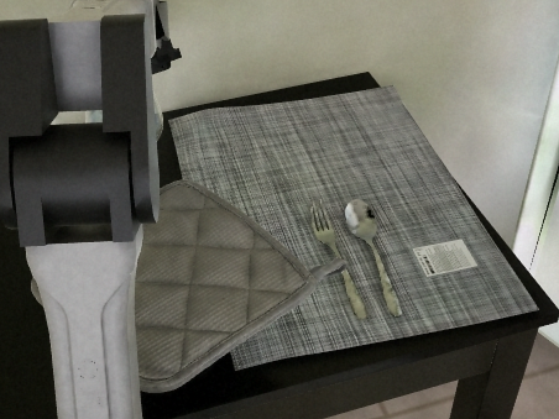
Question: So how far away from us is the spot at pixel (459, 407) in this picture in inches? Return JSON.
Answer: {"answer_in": 42.0}

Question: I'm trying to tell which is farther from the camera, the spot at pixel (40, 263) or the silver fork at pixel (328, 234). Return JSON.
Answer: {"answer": "silver fork at pixel (328, 234)"}

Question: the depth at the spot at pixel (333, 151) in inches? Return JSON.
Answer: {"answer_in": 43.6}

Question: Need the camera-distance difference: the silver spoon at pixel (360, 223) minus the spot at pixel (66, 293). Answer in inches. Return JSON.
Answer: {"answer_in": 20.1}

